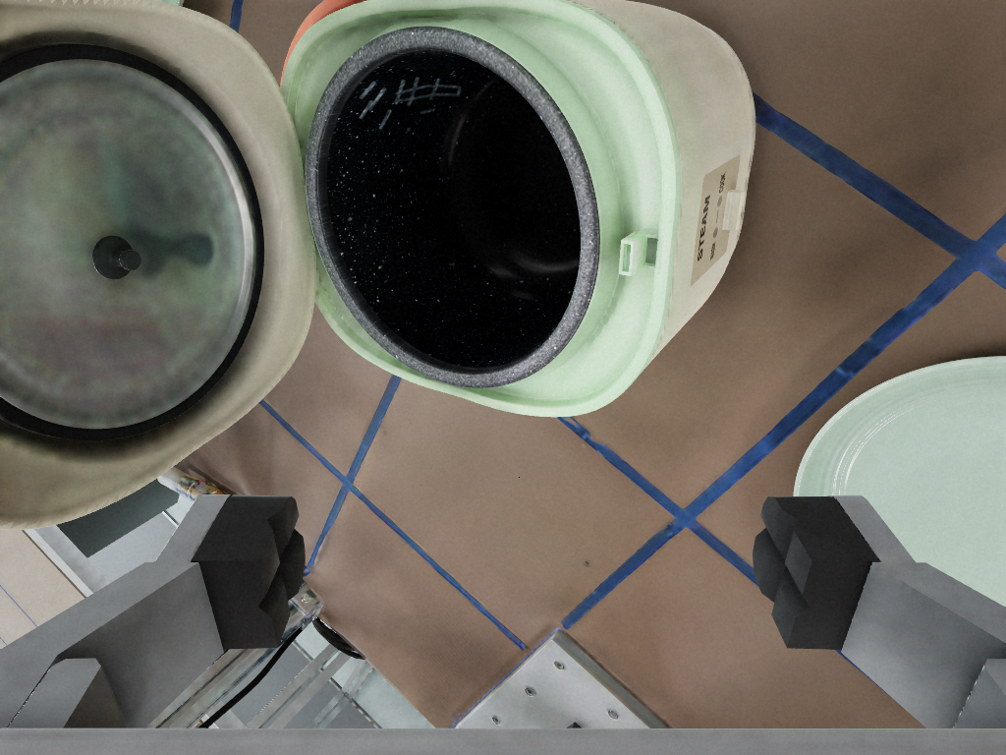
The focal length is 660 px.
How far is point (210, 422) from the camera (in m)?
0.29
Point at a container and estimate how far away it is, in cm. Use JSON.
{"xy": [480, 211], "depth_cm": 37.1}
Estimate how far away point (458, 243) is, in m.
0.38
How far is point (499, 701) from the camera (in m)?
0.66
